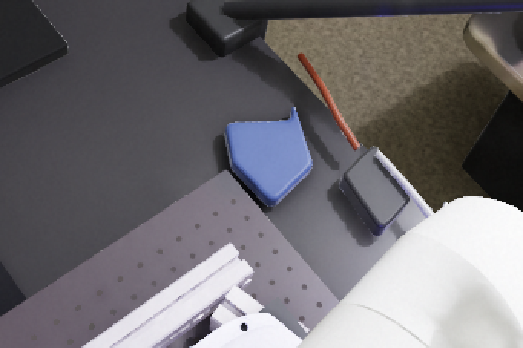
1. Looking at the picture, what's the actual width of the blue block? Use a full sentence.
The real width of the blue block is roughly 93 millimetres.
2. What's the depth of the blue block in this frame? Use a full sentence.
The camera sees the blue block at a depth of 976 millimetres.
